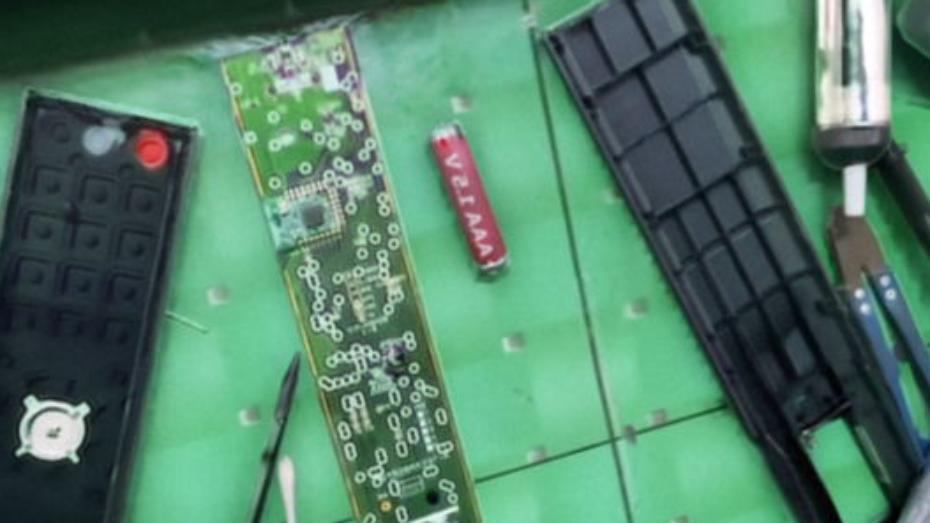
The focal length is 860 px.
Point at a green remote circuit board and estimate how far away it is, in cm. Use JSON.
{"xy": [313, 165], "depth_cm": 23.9}
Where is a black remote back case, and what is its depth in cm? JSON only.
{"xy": [726, 172], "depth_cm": 25.9}
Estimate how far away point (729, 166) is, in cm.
26.1
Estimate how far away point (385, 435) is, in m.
0.25
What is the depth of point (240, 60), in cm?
23.2
